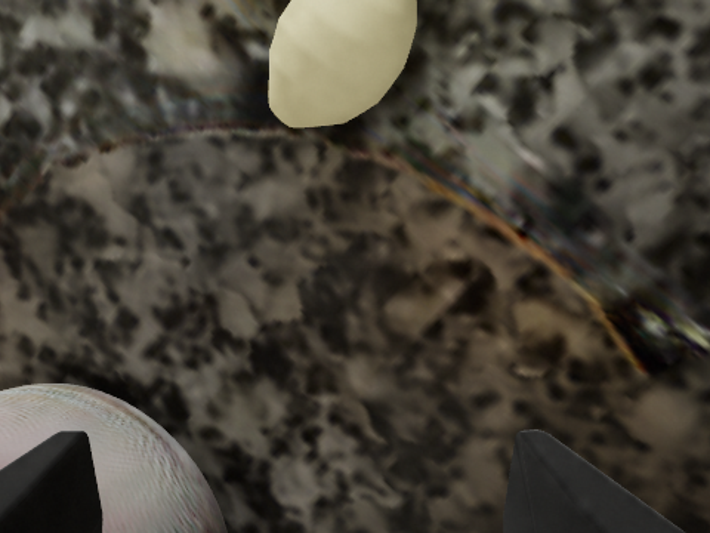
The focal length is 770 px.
### How far does the camera sit from pixel (x=28, y=434)? Reply in plain English.
It's 14.6 centimeters away.

### Could you tell me how far apart pixel (x=335, y=117) and pixel (x=28, y=434) really are? Reply in plain English.
I get 8.4 centimeters.

### How much distance separates the camera from pixel (x=197, y=518)? Reply in plain English.
I'd estimate 16.3 centimeters.

### Guess how far pixel (x=527, y=470) is from the lens. Reply in plain English.
It's roughly 7.6 centimeters from the lens.

### Is pixel (x=516, y=504) in front of pixel (x=335, y=117), as seen from the camera?
yes

### Checking: how far is pixel (x=190, y=462) from my camera right now? Reply in plain English.
I'd estimate 17.3 centimeters.

### Give the depth of pixel (x=280, y=24) relative to the camera. Reply in plain English.
Approximately 13.4 centimeters.

### In the actual world, pixel (x=527, y=470) is how far from pixel (x=190, y=462)? Reply in plain English.
It's about 11.4 centimeters.

